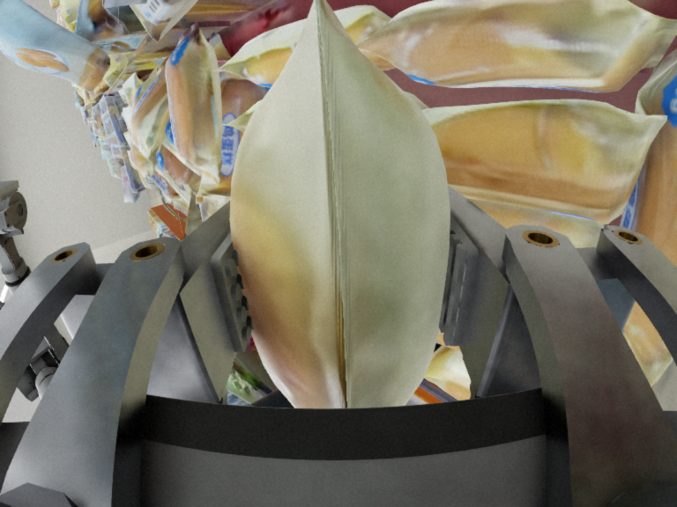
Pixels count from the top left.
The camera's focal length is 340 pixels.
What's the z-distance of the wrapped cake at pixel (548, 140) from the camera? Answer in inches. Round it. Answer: 4 inches
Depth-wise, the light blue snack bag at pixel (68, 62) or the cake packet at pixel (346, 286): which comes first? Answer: The cake packet
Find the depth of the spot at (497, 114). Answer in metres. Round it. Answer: 0.13 metres
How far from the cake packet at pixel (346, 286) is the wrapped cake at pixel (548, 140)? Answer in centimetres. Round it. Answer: 12 centimetres
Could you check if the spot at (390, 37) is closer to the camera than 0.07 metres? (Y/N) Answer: N
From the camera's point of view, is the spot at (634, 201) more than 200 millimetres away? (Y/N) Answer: N
